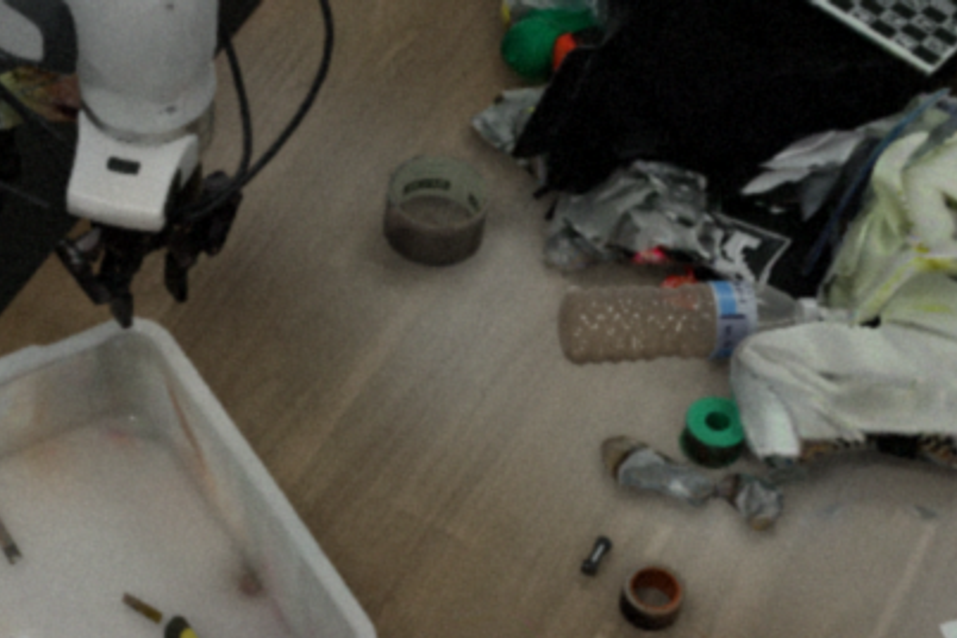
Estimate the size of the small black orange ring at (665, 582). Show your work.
Real span ≈ 5.0 cm
Edges: (641, 628), (662, 564)
Apparent span = √((662 - 641)² + (628 - 564)²) = 67 px
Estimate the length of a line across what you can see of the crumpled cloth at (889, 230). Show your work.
Real span ≈ 12.9 cm
Edges: (889, 145), (889, 304)
Apparent span = 304 - 145 = 159 px
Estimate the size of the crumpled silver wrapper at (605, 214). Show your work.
Real span ≈ 12.3 cm
Edges: (552, 217), (704, 210)
Apparent span = √((704 - 552)² + (217 - 210)²) = 152 px
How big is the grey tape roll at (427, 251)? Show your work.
Real span ≈ 9.6 cm
Edges: (430, 266), (442, 154)
Apparent span = √((442 - 430)² + (266 - 154)²) = 113 px
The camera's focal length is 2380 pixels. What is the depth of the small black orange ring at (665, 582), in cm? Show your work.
Distance from the camera = focal length × real span / apparent span = 2380 × 5.0 / 67 = 177.6 cm
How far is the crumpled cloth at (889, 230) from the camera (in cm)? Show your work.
Distance from the camera = focal length × real span / apparent span = 2380 × 12.9 / 159 = 193.1 cm
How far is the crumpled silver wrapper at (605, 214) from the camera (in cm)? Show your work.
Distance from the camera = focal length × real span / apparent span = 2380 × 12.3 / 152 = 192.6 cm
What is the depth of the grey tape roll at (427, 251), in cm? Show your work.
Distance from the camera = focal length × real span / apparent span = 2380 × 9.6 / 113 = 202.2 cm
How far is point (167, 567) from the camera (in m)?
1.767
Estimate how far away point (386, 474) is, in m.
1.823
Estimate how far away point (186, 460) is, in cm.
179.8
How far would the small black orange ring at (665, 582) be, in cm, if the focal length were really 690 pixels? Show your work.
Distance from the camera = focal length × real span / apparent span = 690 × 5.0 / 67 = 51.5 cm
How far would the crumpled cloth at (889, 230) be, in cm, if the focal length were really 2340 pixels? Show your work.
Distance from the camera = focal length × real span / apparent span = 2340 × 12.9 / 159 = 189.8 cm
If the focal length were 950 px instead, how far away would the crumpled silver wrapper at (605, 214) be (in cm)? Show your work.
Distance from the camera = focal length × real span / apparent span = 950 × 12.3 / 152 = 76.9 cm
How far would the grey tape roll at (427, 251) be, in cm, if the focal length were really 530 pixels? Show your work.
Distance from the camera = focal length × real span / apparent span = 530 × 9.6 / 113 = 45.0 cm
